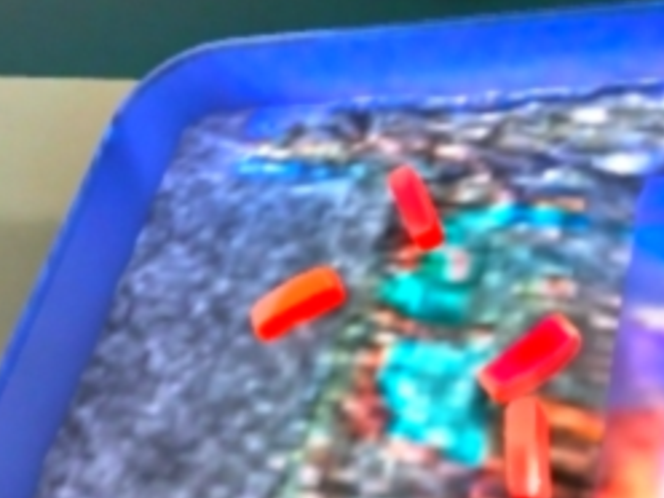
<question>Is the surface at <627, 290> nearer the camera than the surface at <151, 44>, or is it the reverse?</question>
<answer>surface at <627, 290></answer>
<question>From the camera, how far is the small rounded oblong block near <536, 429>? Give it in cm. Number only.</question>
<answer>29.8</answer>
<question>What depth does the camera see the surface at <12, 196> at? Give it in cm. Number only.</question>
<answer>49.9</answer>
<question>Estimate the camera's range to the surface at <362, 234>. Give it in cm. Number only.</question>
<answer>38.7</answer>
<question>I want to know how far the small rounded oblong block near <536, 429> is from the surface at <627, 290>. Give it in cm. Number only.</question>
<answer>6.4</answer>
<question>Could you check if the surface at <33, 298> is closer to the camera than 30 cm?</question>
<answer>no</answer>
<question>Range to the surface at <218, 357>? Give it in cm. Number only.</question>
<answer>38.2</answer>
